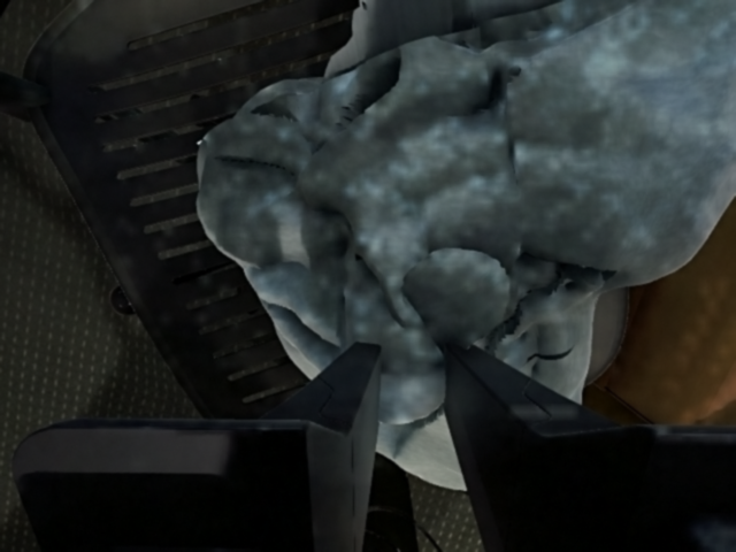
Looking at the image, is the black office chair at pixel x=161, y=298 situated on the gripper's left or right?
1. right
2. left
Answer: 2. left
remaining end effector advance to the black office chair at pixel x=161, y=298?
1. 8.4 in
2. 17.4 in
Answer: 1. 8.4 in
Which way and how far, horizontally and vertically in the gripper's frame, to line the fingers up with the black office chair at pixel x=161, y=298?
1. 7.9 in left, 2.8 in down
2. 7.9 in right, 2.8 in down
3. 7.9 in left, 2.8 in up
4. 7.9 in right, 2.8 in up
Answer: 1. 7.9 in left, 2.8 in down
